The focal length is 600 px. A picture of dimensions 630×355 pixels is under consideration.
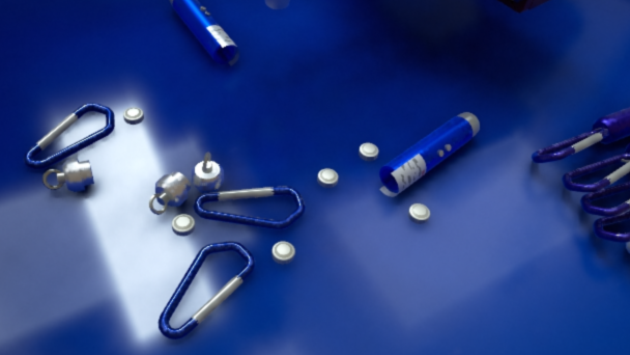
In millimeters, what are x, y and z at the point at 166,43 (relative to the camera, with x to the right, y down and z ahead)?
(-78, -71, 316)

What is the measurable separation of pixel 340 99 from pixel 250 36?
6.7cm

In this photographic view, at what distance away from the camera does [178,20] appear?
331 millimetres

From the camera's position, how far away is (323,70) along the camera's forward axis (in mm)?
314

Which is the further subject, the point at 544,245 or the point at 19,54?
the point at 19,54

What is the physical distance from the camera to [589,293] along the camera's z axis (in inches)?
9.28

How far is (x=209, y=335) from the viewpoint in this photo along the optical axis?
8.22 inches

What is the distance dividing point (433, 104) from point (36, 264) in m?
0.195

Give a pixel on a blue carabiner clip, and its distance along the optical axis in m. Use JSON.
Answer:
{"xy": [221, 216], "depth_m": 0.239}

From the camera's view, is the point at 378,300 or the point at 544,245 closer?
the point at 378,300

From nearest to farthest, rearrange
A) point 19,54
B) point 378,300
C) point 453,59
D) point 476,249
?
point 378,300, point 476,249, point 19,54, point 453,59

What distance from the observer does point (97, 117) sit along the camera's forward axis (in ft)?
0.900

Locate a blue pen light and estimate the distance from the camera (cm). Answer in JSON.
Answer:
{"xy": [220, 50], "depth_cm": 31.4}

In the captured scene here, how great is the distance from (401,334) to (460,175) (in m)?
0.087

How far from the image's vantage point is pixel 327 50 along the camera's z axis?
1.067 ft

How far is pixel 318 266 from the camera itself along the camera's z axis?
23.2 cm

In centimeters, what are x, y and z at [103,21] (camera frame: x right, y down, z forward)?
(-11.4, -8.4, 32.3)

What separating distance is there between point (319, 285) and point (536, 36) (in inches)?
8.65

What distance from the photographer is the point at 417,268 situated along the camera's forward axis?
0.236m
